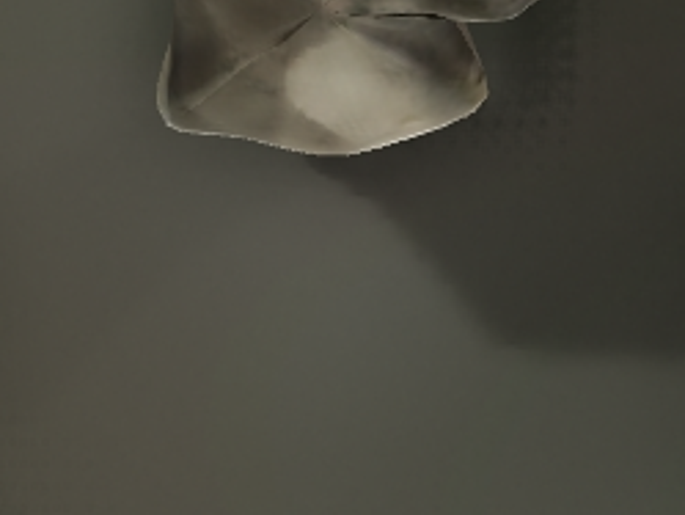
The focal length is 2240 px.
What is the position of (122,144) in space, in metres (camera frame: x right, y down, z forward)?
(-0.016, -0.008, 0.160)

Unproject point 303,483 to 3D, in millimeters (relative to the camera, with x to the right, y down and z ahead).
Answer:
(-3, 18, 182)

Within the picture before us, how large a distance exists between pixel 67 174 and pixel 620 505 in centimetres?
5.4

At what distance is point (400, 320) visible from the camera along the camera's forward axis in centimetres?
17.0

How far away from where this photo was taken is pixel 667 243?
0.163 metres

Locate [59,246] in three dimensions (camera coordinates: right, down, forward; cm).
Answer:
(-2.1, -0.1, 16.6)

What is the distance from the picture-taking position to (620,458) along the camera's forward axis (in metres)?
0.179

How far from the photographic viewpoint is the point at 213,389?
0.176 m

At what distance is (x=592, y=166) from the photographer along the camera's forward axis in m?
0.159

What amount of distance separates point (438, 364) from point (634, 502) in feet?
0.072

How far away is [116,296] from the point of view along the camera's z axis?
169 mm

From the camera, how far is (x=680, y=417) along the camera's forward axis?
0.175 meters

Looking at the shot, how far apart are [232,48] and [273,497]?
51 mm

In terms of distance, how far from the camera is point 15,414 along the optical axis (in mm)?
179

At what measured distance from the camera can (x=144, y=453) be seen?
18.1 cm
